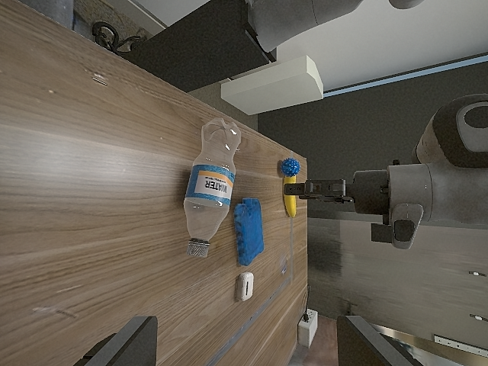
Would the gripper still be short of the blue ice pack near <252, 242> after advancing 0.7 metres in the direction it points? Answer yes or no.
no
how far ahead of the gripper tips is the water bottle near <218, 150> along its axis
22.9 centimetres
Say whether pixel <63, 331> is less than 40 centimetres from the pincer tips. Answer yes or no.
yes
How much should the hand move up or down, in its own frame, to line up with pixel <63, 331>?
7.0 centimetres down
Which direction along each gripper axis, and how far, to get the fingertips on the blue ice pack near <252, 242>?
1.9 centimetres right, 3.5 centimetres down and 39.3 centimetres forward
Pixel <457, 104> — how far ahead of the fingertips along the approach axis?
19.2 centimetres
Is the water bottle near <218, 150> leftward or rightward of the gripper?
left
